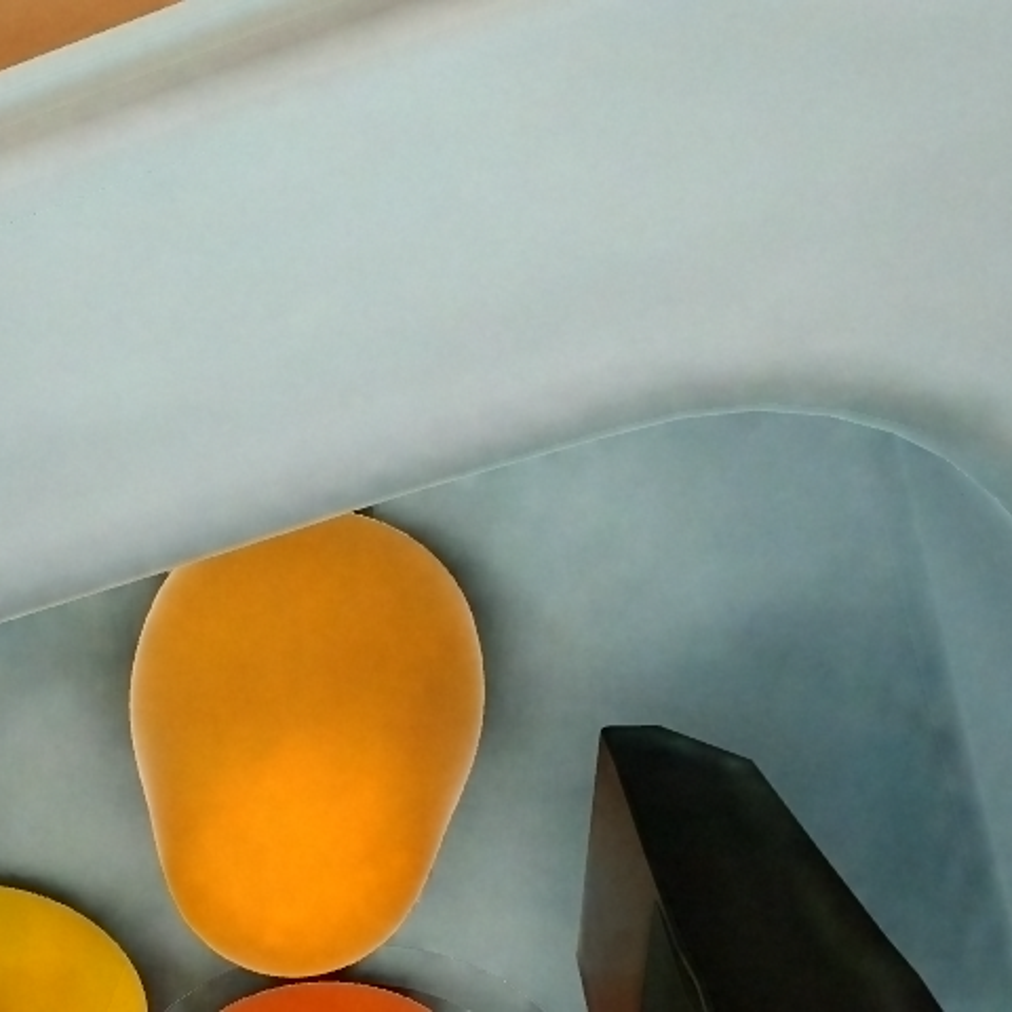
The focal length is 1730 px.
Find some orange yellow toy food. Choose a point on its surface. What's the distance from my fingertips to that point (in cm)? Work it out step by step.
Where the fingertips would meet: pixel (287, 826), depth ~ 14.2 cm
Orange yellow toy food: pixel (292, 665), depth ~ 14.1 cm
Forward = object depth - fingertip depth = 14.1 - 14.2 = -0.1 cm
Right of the fingertips ~ 0.0 cm
Down from the fingertips ~ -1.3 cm
Straight-line distance = sqrt(forward**2 + right**2 + down**2) = sqrt((-0.1)**2 + 0.0**2 + (-1.3)**2) = 1.3 cm
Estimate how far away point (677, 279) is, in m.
0.09
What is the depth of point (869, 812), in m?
0.17
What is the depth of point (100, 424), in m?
0.10
